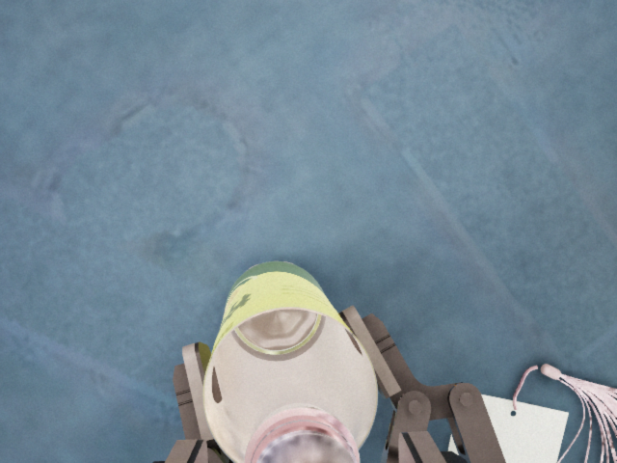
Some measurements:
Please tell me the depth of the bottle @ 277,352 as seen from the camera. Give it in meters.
0.190 m
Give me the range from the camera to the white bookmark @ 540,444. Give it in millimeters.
366 mm
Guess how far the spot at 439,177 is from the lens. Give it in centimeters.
36.0 cm
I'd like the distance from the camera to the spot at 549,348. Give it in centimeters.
36.5 cm
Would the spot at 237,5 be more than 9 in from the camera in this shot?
yes
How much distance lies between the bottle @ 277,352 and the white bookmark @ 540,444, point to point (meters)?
0.252 m
